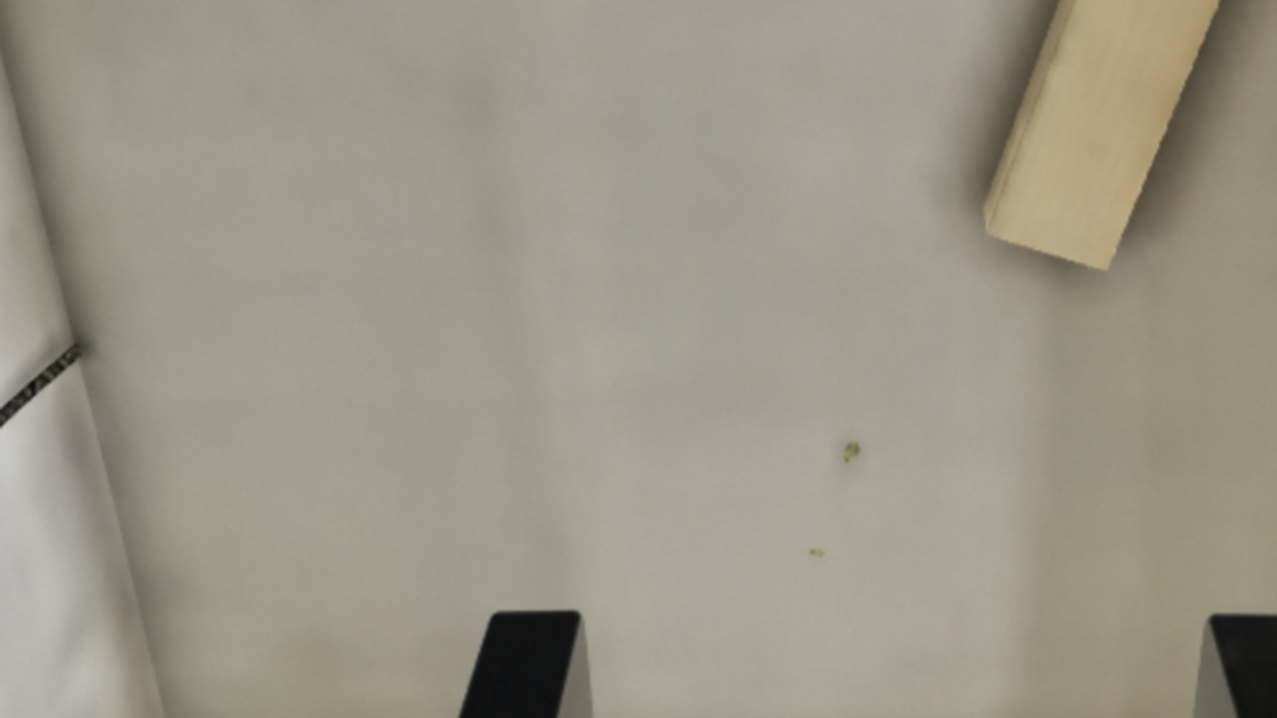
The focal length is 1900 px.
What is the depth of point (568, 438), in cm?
41.0
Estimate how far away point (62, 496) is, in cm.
39.4
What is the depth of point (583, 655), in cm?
14.7
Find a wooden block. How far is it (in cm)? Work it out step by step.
Position in the image: (1076, 164)
Edge pixels: (1050, 28), (1186, 79)
Size in pixels = sqrt((1186 - 1050)**2 + (79 - 28)**2) = 145 px
Actual size ~ 2.7 cm
Distance from the camera = focal length * actual size / size in pixels = 1900 * 2.7 / 145 = 35.4 cm
